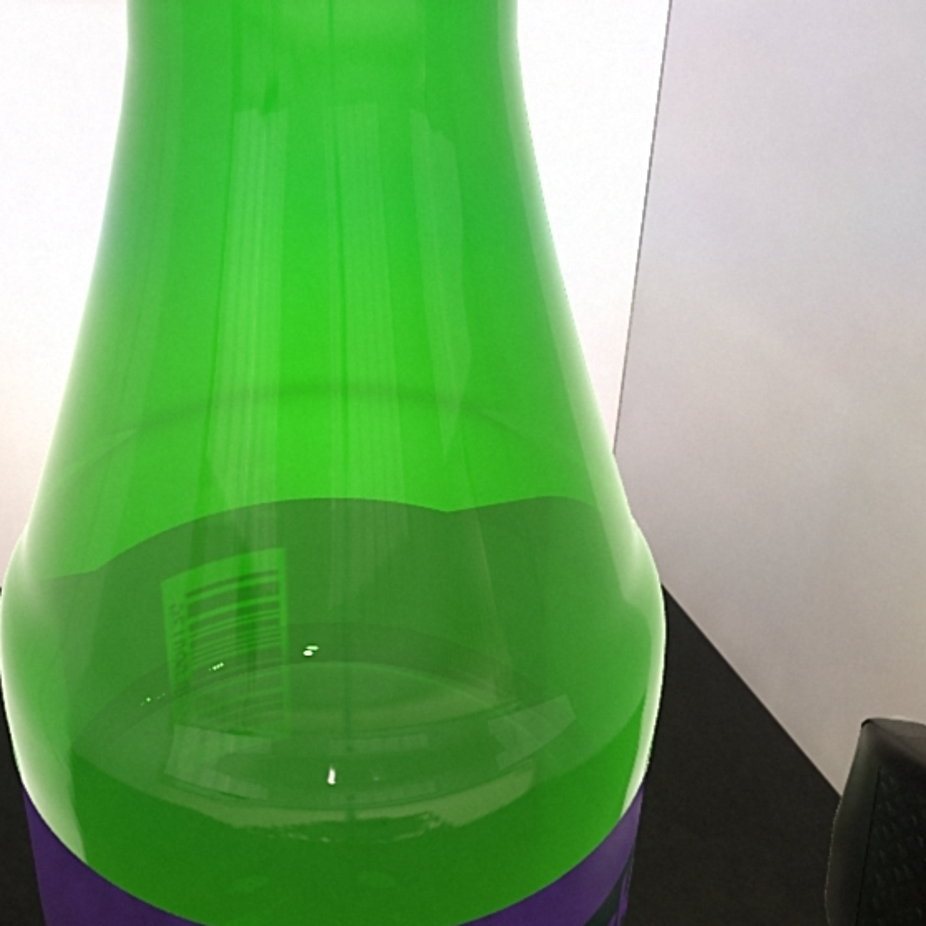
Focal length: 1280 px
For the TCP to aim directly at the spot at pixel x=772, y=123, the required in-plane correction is 4.7 inches right and 1.9 inches up.
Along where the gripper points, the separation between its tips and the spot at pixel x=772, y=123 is 8.6 inches.
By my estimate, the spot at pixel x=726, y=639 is 14.7 inches from the camera.
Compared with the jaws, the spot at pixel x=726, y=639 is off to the right.
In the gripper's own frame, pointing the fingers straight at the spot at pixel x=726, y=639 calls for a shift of 5.1 inches right and 3.8 inches down.
